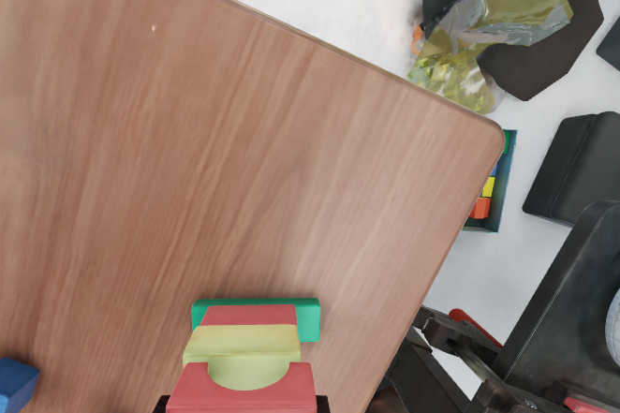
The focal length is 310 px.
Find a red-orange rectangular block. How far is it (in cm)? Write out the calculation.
Position in the image: (281, 312)
Edges: (205, 313), (296, 317)
Apparent span = √((296 − 205)² + (317 − 313)²) = 91 px
True span ≈ 6.0 cm
Depth = focal length × true span ÷ apparent span = 310 × 6.0 ÷ 91 = 20.4 cm
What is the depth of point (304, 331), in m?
0.22
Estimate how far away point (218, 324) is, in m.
0.19
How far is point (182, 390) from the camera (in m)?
0.13
